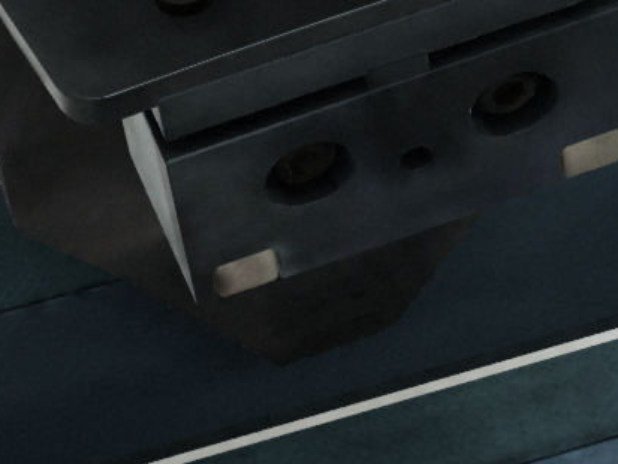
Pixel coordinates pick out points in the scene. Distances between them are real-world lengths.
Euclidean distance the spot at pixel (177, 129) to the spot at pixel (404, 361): 14 centimetres
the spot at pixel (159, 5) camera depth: 29 centimetres
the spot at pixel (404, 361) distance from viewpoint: 43 centimetres
